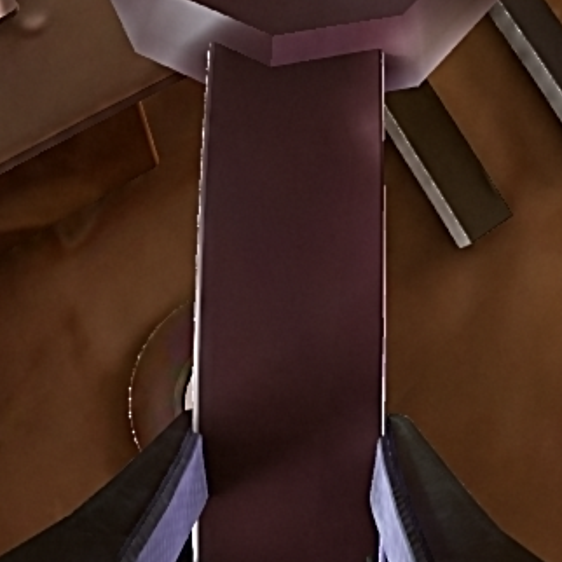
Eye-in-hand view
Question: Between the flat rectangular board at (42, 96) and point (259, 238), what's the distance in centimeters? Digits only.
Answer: 10.6

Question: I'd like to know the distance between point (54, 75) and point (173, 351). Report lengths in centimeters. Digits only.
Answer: 13.8

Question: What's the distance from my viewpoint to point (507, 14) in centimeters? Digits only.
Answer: 29.6

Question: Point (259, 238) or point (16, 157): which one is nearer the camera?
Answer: point (259, 238)

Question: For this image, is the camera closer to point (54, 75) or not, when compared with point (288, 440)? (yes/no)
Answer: no

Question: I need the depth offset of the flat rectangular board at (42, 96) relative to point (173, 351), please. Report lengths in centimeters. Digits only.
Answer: -11.0

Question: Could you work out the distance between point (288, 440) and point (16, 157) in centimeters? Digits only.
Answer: 11.7

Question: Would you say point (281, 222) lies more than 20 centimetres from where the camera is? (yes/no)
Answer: no

